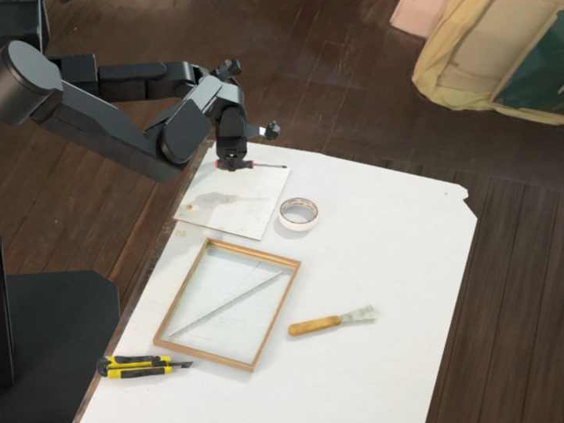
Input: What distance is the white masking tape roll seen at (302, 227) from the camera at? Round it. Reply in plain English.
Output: The distance from the camera to the white masking tape roll seen at (302, 227) is 317 cm.
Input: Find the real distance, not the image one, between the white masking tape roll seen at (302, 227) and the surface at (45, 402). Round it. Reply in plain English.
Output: The distance separating the white masking tape roll seen at (302, 227) and the surface at (45, 402) is roughly 75 cm.
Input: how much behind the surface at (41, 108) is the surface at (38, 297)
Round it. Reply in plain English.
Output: The distance from the camera to the surface at (38, 297) exceeds that to the surface at (41, 108) by 96 cm.
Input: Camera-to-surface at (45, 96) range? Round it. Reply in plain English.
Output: From the lens, the surface at (45, 96) is about 263 cm away.
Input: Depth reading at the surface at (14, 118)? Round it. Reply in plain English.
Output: The surface at (14, 118) lies at roughly 264 cm from the camera.
